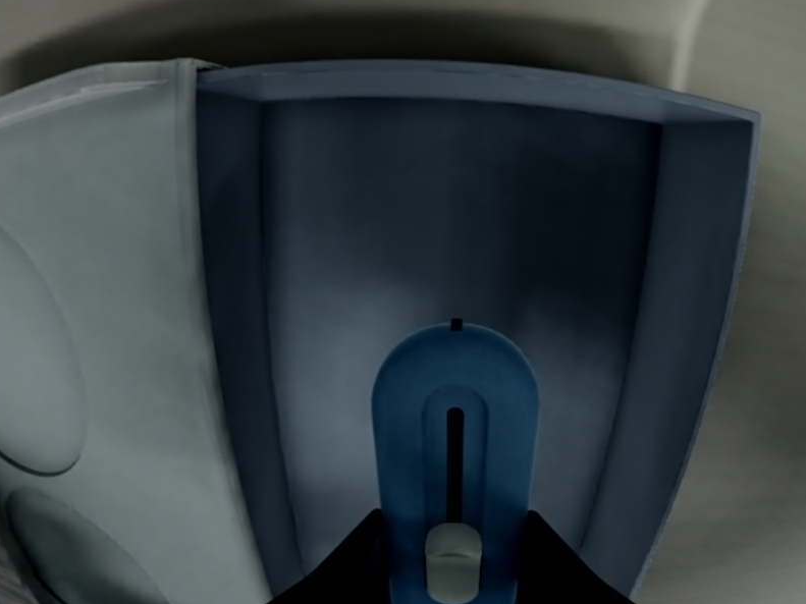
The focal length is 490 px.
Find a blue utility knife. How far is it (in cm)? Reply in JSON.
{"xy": [480, 436], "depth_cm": 8.5}
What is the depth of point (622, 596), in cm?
6.2
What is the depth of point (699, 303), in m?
0.125
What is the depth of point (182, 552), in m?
0.138
